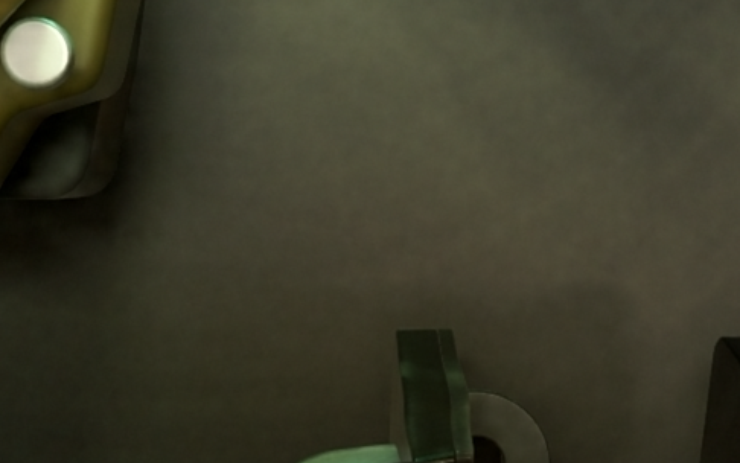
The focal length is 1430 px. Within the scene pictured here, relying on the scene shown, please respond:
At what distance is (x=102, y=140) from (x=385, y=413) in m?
0.054

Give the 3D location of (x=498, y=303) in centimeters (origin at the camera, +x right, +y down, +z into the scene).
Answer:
(1.7, 1.0, 19.3)

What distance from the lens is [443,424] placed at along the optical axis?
0.150 metres

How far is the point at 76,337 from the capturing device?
0.190 m

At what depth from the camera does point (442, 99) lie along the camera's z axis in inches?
7.56

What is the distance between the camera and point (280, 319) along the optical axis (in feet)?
0.630

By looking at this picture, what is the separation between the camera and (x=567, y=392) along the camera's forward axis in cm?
19.4

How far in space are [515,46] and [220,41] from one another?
1.54 inches

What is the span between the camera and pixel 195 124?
7.49 inches

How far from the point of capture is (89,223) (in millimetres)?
190

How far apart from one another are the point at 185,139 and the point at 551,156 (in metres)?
0.049

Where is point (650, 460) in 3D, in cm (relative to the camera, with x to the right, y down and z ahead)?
(3.8, 3.1, 19.5)

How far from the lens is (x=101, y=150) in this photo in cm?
17.1

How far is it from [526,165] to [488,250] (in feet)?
0.040

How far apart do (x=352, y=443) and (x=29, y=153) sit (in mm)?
61

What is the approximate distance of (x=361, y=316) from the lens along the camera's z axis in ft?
0.631

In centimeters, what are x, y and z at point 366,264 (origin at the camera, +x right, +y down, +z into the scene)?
(-0.1, 0.4, 19.2)
